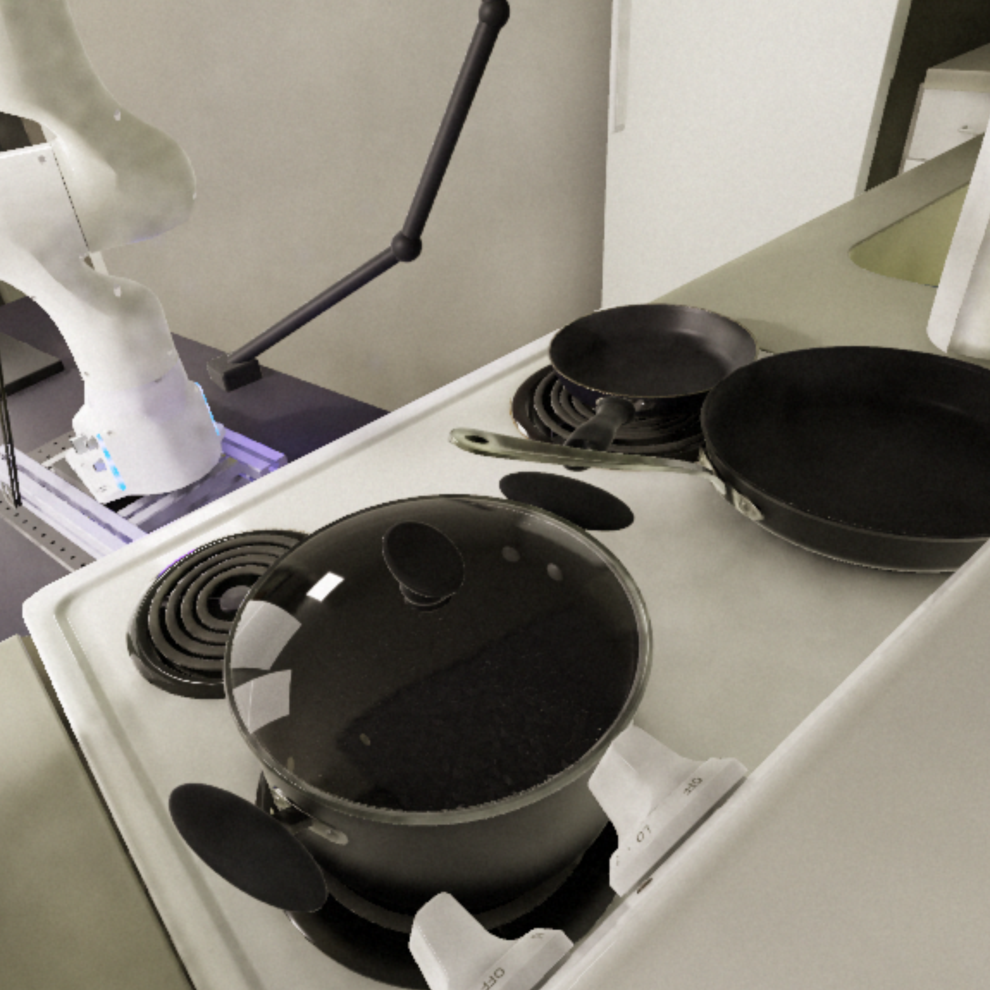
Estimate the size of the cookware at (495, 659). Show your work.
Real size: about 22.5 cm
Edge pixels: (223, 659), (652, 659)
Apparent size = 652 - 223 = 429 px
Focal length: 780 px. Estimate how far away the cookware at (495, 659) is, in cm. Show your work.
Distance from the camera = focal length * real size / apparent size = 780 * 22.5 / 429 = 40.9 cm
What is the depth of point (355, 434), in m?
0.813
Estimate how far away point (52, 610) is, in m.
0.656
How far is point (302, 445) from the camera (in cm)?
113.8
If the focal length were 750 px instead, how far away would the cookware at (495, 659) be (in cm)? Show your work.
Distance from the camera = focal length * real size / apparent size = 750 * 22.5 / 429 = 39.3 cm
